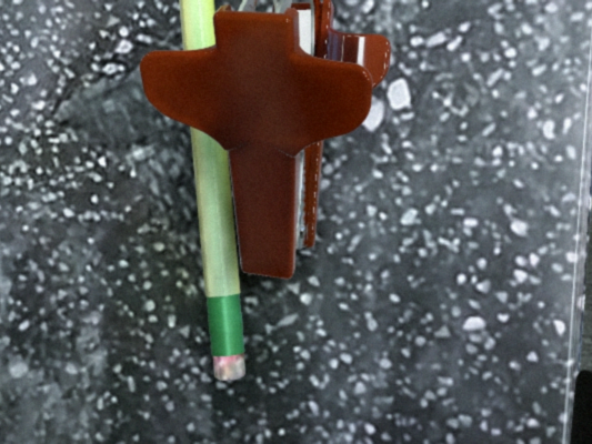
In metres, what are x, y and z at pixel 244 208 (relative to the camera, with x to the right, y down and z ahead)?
(-0.010, -0.003, 0.112)

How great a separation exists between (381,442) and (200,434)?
43 mm

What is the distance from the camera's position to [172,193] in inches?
5.65

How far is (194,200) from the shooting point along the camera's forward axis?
0.142 meters

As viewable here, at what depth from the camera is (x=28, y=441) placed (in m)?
0.154

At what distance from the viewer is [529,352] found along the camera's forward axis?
127 mm

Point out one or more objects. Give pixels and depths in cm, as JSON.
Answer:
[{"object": "pencil", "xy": [227, 351], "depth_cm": 13.3}]

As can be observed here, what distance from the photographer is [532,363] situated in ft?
0.416

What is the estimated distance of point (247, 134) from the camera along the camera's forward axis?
102mm

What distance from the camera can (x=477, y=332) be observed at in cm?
12.9

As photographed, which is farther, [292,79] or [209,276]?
[209,276]

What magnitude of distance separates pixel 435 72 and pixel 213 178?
0.173 ft

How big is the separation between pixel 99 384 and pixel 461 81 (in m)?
0.111

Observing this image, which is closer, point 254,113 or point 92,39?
point 254,113

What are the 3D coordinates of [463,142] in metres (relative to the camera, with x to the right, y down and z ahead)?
(0.035, -0.017, 0.129)

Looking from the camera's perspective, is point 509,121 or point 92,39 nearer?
point 509,121

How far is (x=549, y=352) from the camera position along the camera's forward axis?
0.413 feet

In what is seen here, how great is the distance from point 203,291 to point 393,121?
0.059 m
